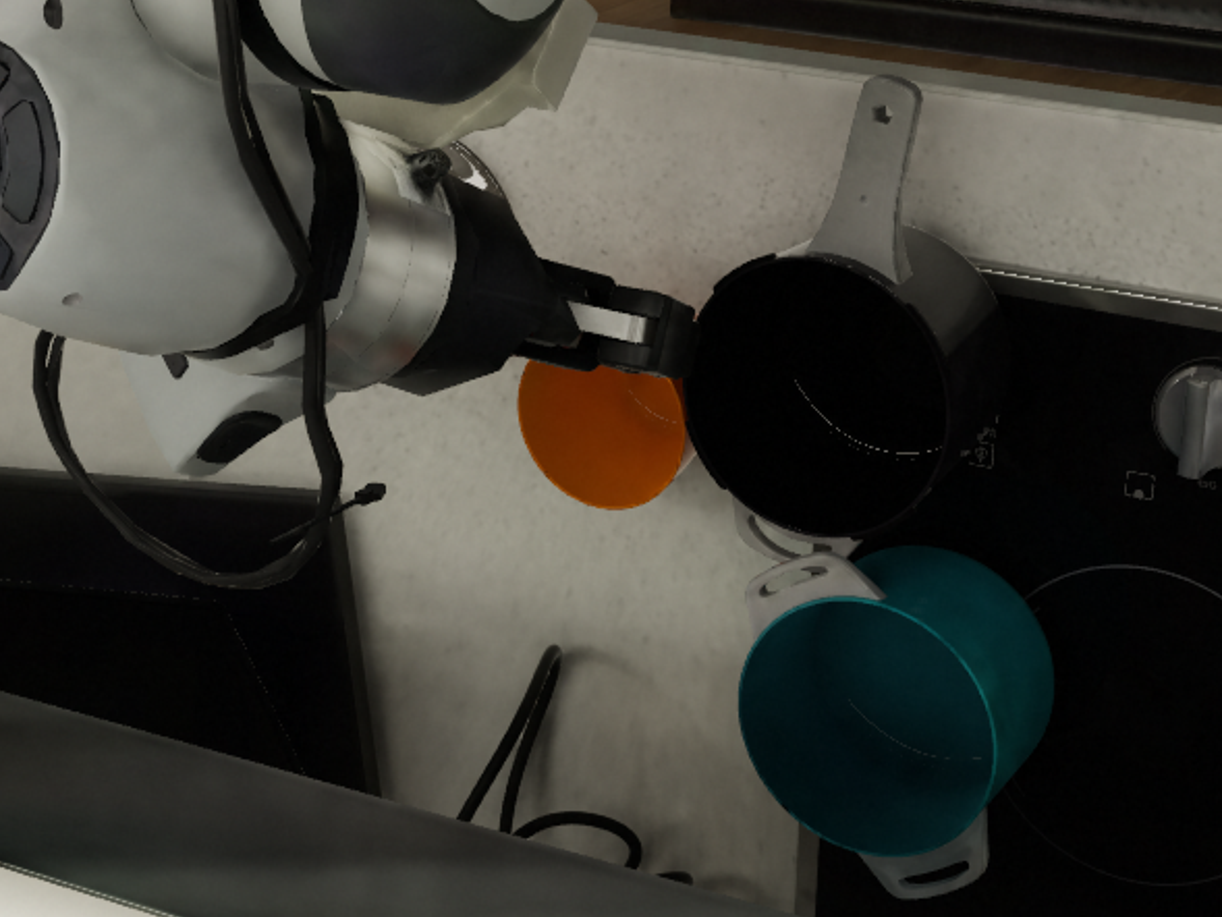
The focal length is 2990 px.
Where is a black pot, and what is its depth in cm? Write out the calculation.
Pixel: (851, 347)
Edges: (755, 258), (988, 431)
Size in pixels = √((988 − 755)² + (431 − 258)²) = 290 px
Physical size ≈ 11.7 cm
Distance from the camera = focal length × physical size ÷ size in pixels = 2990 × 11.7 ÷ 290 = 120.6 cm
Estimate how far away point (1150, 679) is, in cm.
121.6
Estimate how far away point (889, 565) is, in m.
1.211
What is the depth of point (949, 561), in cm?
121.6
